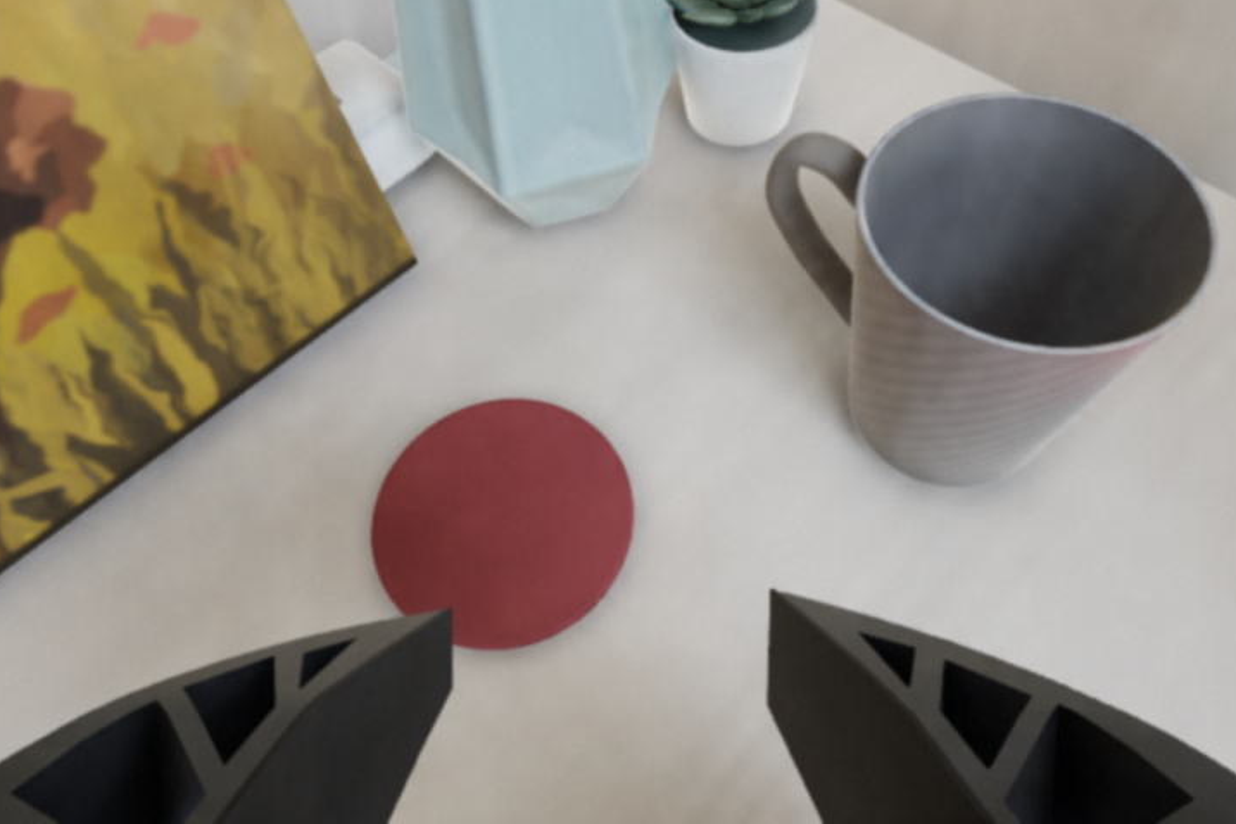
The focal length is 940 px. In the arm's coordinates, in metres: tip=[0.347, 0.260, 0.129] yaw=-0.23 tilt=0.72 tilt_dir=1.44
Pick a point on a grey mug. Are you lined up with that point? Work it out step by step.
Grey mug: at (962, 220)
Going straight down, the gripper lands at: (656, 819)
Error right in the image ≈ 0.106 m
Error up in the image ≈ 0.163 m
Image right, in the arm's axes = (cos(yaw), sin(yaw)) = (cos(-0.23), sin(-0.23)) = (0.974, -0.228)
Image up, in the arm's axes = (-sin(yaw), cos(yaw)) = (0.228, 0.974)
Move = error right × image right + error up × image up = 0.106 × (0.974, -0.228) + 0.163 × (0.228, 0.974) = (0.140, 0.135) m
New position = tip + move = (0.347, 0.260) + (0.140, 0.135) = (0.487, 0.395) m
Distance to move = √(0.140² + 0.135²) = 0.194 m
Lined up (within 0.02 m)? 0.194 ≥ 0.02, so no
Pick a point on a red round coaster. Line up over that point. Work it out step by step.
Red round coaster: at (506, 546)
Going straight down, the gripper lands at: (656, 819)
Error right in the image ≈ -0.047 m
Error up in the image ≈ 0.081 m
Image right, in the arm's axes = (cos(yaw), sin(yaw)) = (cos(-0.23), sin(-0.23)) = (0.974, -0.228)
Image up, in the arm's axes = (-sin(yaw), cos(yaw)) = (0.228, 0.974)
Move = error right × image right + error up × image up = -0.047 × (0.974, -0.228) + 0.081 × (0.228, 0.974) = (-0.027, 0.090) m
New position = tip + move = (0.347, 0.260) + (-0.027, 0.090) = (0.320, 0.350) m
Distance to move = √((-0.027)² + 0.090²) = 0.094 m
Already lined up (within 0.02 m)? 0.094 ≥ 0.02, so no
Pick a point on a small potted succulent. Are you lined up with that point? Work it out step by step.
Small potted succulent: at (732, 4)
Going straight down, the gripper lands at: (656, 819)
Error right in the image ≈ 0.040 m
Error up in the image ≈ 0.259 m
Image right, in the arm's axes = (cos(yaw), sin(yaw)) = (cos(-0.23), sin(-0.23)) = (0.974, -0.228)
Image up, in the arm's axes = (-sin(yaw), cos(yaw)) = (0.228, 0.974)
Move = error right × image right + error up × image up = 0.040 × (0.974, -0.228) + 0.259 × (0.228, 0.974) = (0.098, 0.243) m
New position = tip + move = (0.347, 0.260) + (0.098, 0.243) = (0.445, 0.503) m
Distance to move = √(0.098² + 0.243²) = 0.262 m
Lined up (within 0.02 m)? 0.262 ≥ 0.02, so no
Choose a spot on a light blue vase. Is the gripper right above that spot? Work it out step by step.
Light blue vase: at (565, 49)
Going straight down, the gripper lands at: (656, 819)
Error right in the image ≈ -0.019 m
Error up in the image ≈ 0.215 m
Image right, in the arm's axes = (cos(yaw), sin(yaw)) = (cos(-0.23), sin(-0.23)) = (0.974, -0.228)
Image up, in the arm's axes = (-sin(yaw), cos(yaw)) = (0.228, 0.974)
Move = error right × image right + error up × image up = -0.019 × (0.974, -0.228) + 0.215 × (0.228, 0.974) = (0.031, 0.214) m
New position = tip + move = (0.347, 0.260) + (0.031, 0.214) = (0.378, 0.474) m
Distance to move = √(0.031² + 0.214²) = 0.216 m
Lined up (within 0.02 m)? 0.216 ≥ 0.02, so no
